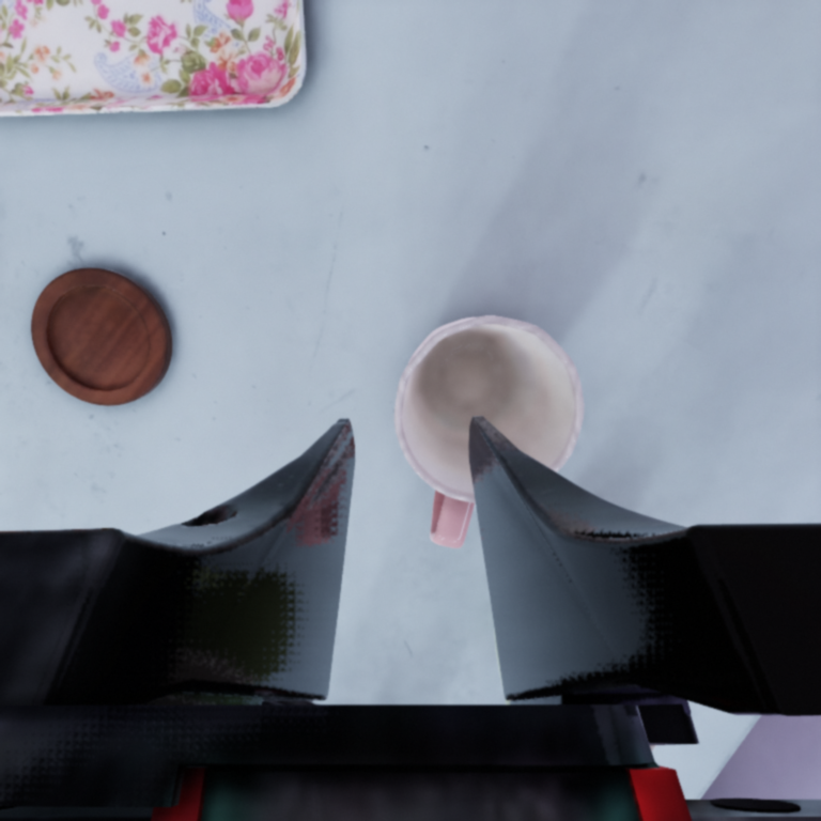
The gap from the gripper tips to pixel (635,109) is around 0.26 metres.
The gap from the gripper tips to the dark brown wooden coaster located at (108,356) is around 0.26 metres.
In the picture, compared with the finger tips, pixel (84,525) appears lower.
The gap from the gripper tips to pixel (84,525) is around 0.32 metres.
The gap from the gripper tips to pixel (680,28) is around 0.30 metres.
